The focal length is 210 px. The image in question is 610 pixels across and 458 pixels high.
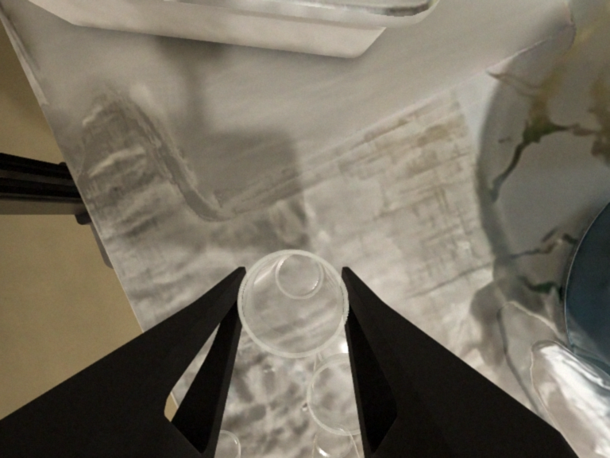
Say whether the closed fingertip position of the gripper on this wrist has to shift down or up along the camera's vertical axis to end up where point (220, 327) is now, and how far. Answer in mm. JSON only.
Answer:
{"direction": "down", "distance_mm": 18}

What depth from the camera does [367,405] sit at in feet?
0.24

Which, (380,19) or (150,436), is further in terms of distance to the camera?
(380,19)

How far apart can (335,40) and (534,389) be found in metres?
0.28

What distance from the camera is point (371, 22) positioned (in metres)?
0.10

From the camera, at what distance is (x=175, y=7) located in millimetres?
118

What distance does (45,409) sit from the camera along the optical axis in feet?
0.12

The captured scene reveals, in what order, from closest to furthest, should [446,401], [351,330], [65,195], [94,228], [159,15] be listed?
[446,401] < [351,330] < [159,15] < [65,195] < [94,228]

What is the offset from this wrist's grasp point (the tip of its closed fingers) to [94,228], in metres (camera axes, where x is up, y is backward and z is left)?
(0.025, -0.612, 0.704)

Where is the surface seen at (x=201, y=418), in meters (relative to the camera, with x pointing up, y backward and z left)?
(-0.064, -0.073, 0.035)

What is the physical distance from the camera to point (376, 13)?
95mm

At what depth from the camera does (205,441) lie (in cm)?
6.9

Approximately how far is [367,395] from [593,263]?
194 mm

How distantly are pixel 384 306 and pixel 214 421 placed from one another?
0.07 meters

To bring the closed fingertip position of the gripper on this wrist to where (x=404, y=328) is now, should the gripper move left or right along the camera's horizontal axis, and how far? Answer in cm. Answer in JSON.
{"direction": "right", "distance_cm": 3.2}

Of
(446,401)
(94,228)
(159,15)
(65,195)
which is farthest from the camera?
(94,228)

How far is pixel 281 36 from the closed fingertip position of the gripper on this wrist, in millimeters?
146

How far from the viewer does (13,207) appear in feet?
1.49

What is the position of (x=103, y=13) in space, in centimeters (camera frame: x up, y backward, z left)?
(13.3, -13.2, 12.4)

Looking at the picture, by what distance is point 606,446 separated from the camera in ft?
0.42

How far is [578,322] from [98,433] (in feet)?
0.86

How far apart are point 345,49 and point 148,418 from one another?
193 mm

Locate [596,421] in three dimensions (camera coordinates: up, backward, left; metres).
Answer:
(-0.116, -0.128, -0.175)

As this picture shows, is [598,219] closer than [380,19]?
No

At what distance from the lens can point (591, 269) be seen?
14.8 cm

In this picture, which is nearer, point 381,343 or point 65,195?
point 381,343
